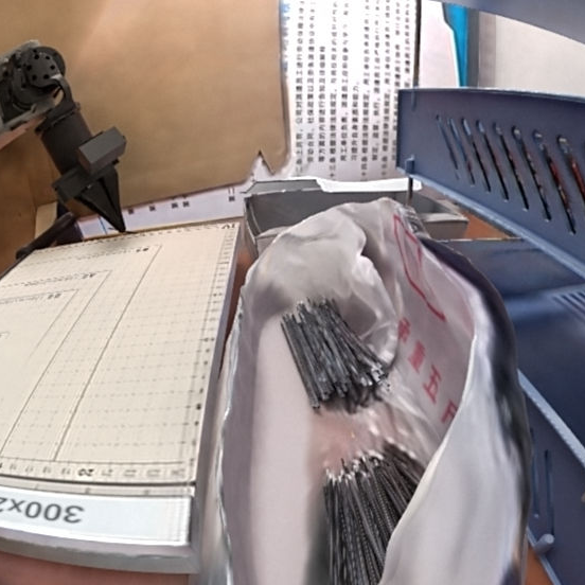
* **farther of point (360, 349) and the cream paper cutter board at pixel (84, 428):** Point (360, 349)
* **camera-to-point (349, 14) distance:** 41.3 centimetres
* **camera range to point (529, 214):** 12.3 centimetres
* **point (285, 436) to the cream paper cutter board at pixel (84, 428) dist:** 10.2 centimetres
